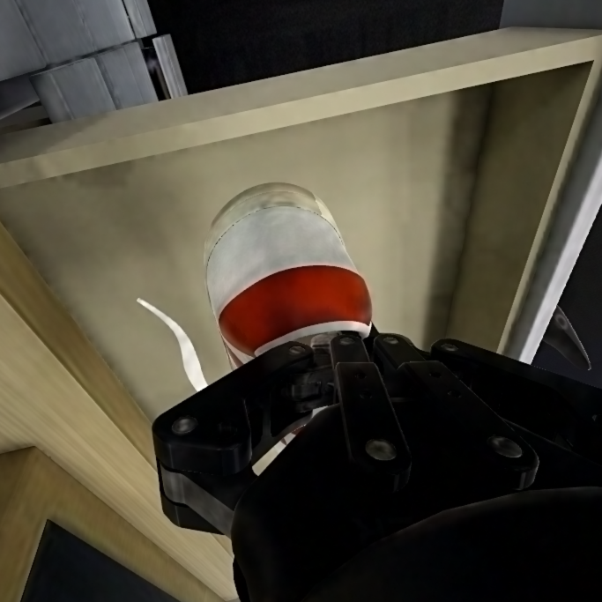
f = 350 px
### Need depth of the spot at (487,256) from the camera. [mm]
about 388 mm

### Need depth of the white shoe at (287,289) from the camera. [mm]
about 108 mm

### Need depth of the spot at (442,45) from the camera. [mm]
about 283 mm

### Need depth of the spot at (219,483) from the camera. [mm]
about 77 mm

